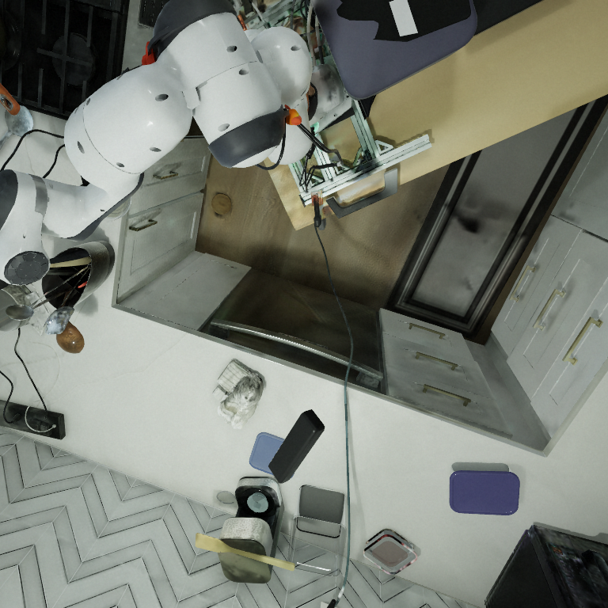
1. Tell me the width of the clear rectangular container @ (317,522) in the real world. (in centimetres) A rough figure will do. Say it as you would aloud.
seventeen centimetres
2. Length of the straight line joining the stove grate @ (92,12) and the clear rectangular container @ (317,522)? (in centimetres) A rough figure will do. Say it as you would aloud.
one hundred sixty centimetres
3. Please tell me how long the clear rectangular container @ (317,522) is. (in centimetres) A rough figure will do. Say it as you would aloud.
twenty-six centimetres
4. The clear rectangular container @ (317,522) or the stove grate @ (92,12): which one is farther away from the camera?
the clear rectangular container
